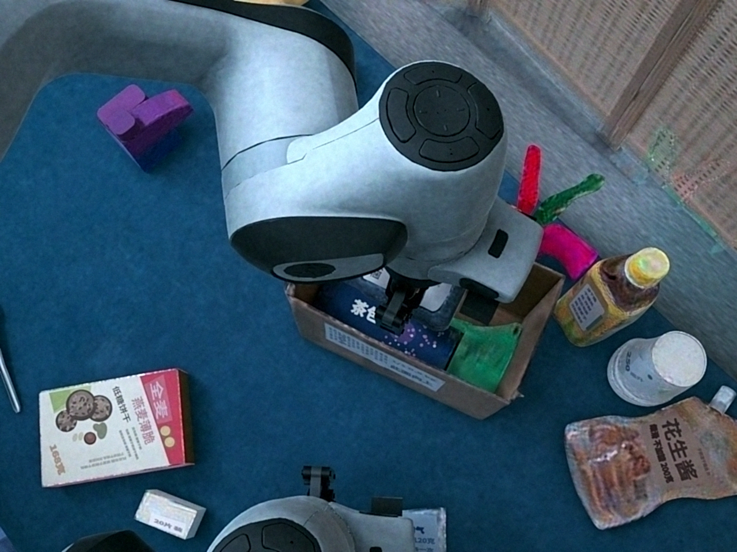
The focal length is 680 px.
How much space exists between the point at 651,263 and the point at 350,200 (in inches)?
14.46

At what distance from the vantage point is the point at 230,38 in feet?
1.348

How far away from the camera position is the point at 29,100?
1.059ft

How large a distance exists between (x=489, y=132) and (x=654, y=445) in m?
0.520

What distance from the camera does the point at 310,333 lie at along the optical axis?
78.6 centimetres

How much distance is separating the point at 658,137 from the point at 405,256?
4.076ft

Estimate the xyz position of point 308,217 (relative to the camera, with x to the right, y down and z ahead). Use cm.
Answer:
(-3.4, -3.4, 39.2)

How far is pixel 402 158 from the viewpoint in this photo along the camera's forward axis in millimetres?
363

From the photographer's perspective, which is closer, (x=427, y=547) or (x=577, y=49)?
(x=427, y=547)

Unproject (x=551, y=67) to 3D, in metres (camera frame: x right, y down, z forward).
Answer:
(0.452, -0.516, 1.687)

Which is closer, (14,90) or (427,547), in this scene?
(14,90)

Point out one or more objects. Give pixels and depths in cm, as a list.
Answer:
- brown spouted pouch (608,470): 73.8 cm
- purple toy block (148,158): 86.8 cm
- yellow-capped bottle (613,309): 68.2 cm

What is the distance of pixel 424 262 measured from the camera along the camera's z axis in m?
0.484

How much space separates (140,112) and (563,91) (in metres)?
1.196

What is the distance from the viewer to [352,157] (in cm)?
37.8

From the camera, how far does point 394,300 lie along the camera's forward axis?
0.588m

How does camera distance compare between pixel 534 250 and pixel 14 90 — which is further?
pixel 534 250

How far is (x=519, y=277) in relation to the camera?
50.1 centimetres
